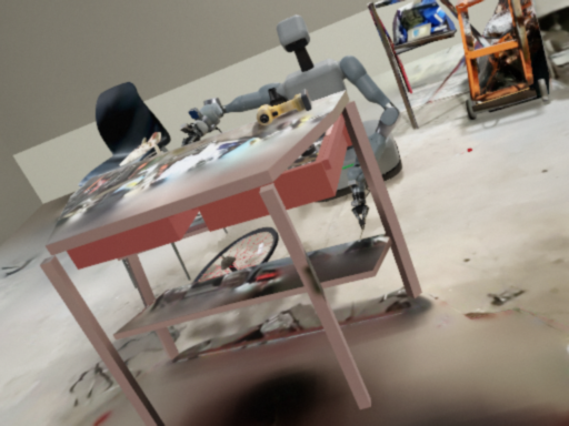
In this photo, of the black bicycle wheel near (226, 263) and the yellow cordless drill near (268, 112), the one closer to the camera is the yellow cordless drill.
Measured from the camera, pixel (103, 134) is 12 ft away.
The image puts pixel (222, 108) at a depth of 11 ft.
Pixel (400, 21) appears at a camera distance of 13 ft.
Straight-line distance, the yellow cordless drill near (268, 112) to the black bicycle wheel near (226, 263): 4 ft.
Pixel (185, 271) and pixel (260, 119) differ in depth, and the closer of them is pixel (260, 119).
